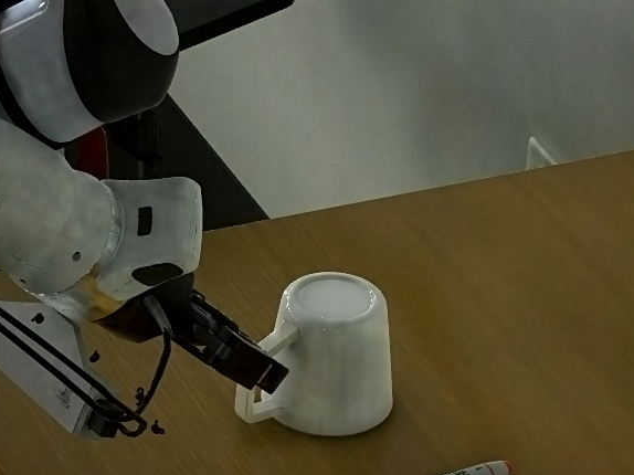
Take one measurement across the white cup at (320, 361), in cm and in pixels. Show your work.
Real span ~ 11.9 cm
Edge pixels: (307, 433), (337, 272)
Apparent span = sqrt((337 - 307)**2 + (433 - 272)**2) = 164 px
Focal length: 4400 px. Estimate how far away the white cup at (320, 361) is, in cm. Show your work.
Distance = focal length * real span / apparent span = 4400 * 11.9 / 164 = 319.3 cm
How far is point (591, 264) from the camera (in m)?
3.38
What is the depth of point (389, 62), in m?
4.24
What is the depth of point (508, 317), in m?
3.31
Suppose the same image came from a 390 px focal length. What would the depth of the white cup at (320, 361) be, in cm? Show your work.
Distance = focal length * real span / apparent span = 390 * 11.9 / 164 = 28.3 cm
